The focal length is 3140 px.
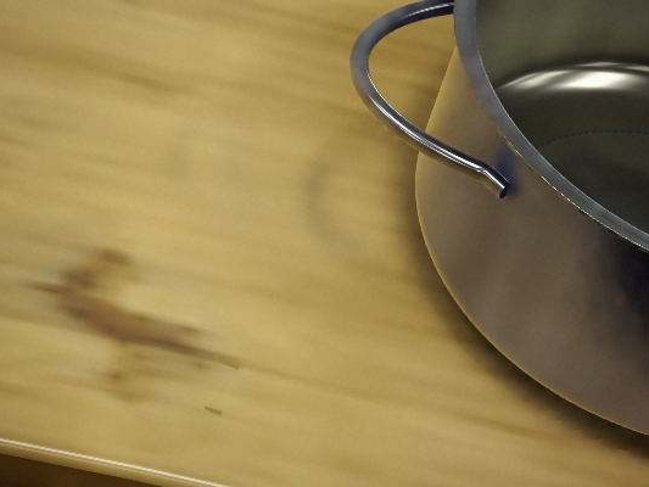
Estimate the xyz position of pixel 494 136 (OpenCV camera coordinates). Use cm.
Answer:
(3.2, -2.0, 59.3)

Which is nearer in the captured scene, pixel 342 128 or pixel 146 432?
pixel 146 432

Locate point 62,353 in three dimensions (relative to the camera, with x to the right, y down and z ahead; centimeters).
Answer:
(-5.0, 2.1, 59.6)

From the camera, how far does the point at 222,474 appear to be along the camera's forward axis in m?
0.584

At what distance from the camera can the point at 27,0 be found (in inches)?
26.22

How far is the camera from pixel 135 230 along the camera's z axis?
624mm

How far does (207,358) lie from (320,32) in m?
0.104

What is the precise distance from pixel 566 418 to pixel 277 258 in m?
0.066

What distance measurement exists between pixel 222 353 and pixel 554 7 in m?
0.115

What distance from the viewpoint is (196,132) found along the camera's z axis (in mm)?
648

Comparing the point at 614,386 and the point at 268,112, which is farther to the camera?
the point at 268,112

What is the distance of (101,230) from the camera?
0.622 meters

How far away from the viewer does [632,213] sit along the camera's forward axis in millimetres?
659

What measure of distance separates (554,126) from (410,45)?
37mm

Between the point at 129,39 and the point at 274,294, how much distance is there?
0.076 metres

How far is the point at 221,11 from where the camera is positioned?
0.676m

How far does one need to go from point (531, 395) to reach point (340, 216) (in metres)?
0.056

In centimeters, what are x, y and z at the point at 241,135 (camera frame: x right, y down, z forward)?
(-1.7, -2.2, 65.0)

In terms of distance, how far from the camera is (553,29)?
67.1cm

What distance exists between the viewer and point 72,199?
2.055 ft
